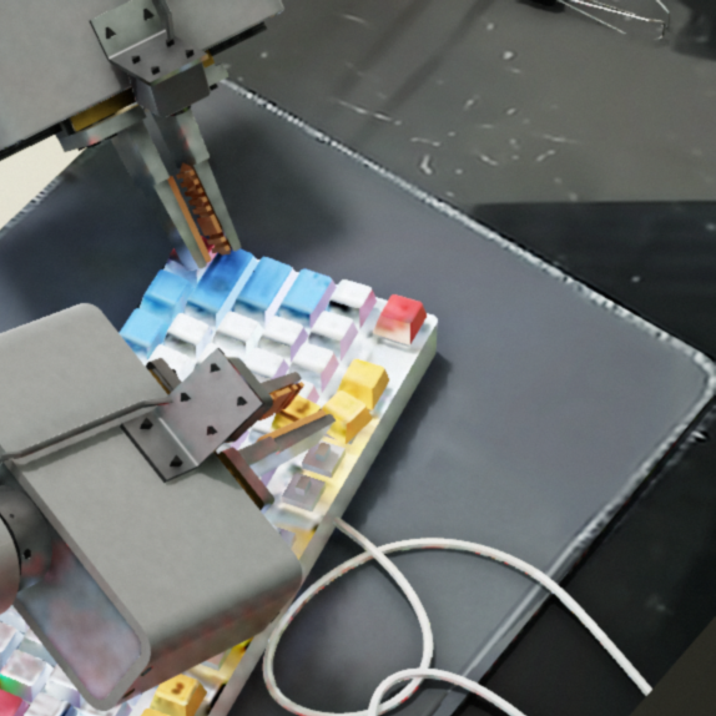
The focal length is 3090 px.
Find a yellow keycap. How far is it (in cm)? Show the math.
Position in the image: (348, 427)
Edge pixels: (328, 401), (359, 432)
Apparent size = √((359 - 328)² + (432 - 401)²) = 44 px
Physical size ≈ 1.8 cm
Depth = focal length × physical size / apparent size = 3090 × 1.8 / 44 = 126.4 cm
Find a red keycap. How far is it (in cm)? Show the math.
Position in the image: (403, 319)
Edge pixels: (393, 339), (410, 299)
Apparent size = √((410 - 393)² + (339 - 299)²) = 43 px
Physical size ≈ 1.8 cm
Depth = focal length × physical size / apparent size = 3090 × 1.8 / 43 = 129.3 cm
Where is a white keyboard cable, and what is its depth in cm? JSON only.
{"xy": [378, 555], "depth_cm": 122.1}
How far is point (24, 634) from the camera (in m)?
1.194
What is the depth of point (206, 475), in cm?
112.5
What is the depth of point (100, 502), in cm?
109.2
